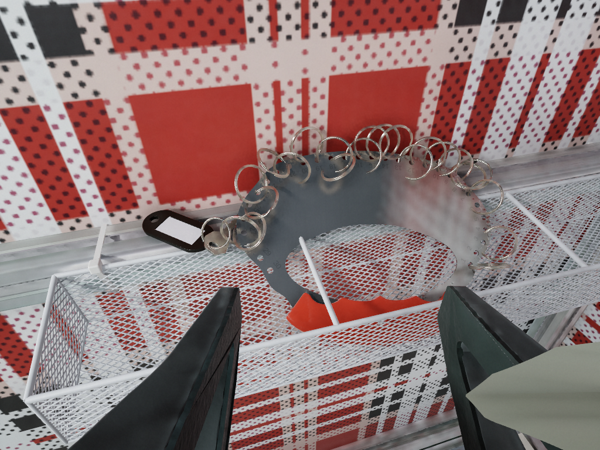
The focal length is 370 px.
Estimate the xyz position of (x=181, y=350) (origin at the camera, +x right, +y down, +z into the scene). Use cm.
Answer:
(-2.4, 2.5, 7.5)

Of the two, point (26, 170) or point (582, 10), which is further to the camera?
point (582, 10)

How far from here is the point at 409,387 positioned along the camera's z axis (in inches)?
20.37

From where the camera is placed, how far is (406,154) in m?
0.27

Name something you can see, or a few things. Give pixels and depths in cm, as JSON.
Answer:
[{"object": "keys", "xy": [188, 233], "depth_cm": 22.5}, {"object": "keyring", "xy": [275, 210], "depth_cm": 23.2}]

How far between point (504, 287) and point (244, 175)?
0.17 meters

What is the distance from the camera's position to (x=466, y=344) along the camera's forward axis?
0.09 metres

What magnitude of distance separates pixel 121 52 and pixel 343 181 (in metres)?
0.14

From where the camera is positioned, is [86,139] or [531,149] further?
[531,149]

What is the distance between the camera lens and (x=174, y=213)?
0.778 ft

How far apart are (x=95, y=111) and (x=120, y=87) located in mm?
19

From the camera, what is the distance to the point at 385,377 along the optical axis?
0.48 meters

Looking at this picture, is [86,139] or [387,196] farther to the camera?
[387,196]

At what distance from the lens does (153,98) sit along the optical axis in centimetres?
20.3

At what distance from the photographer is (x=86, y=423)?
0.596ft

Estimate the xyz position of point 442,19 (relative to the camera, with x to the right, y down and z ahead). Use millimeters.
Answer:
(85, -123, 221)

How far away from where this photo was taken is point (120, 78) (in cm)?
19.3

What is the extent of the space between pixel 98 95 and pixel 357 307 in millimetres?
186
